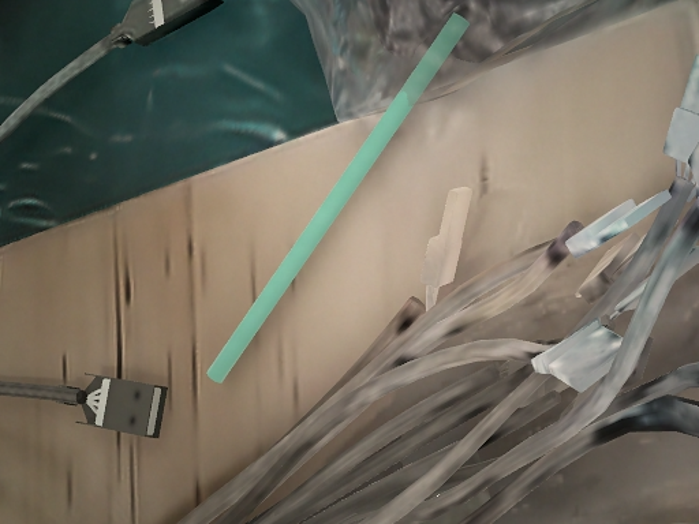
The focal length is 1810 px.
The finished cable at pixel column 145, row 29 is how far from the thin green stick at pixel column 249, row 321 (centimetres)? Digits only.
=> 9.0
Measure how far the grey cable plug at pixel column 126, row 401 and the spot at pixel column 227, row 370 are from each other. Use centimetres. Digits only.
=> 3.2
Camera-to-thin green stick at pixel column 249, row 321 range (centimetres)? Digits only.
=> 39.7
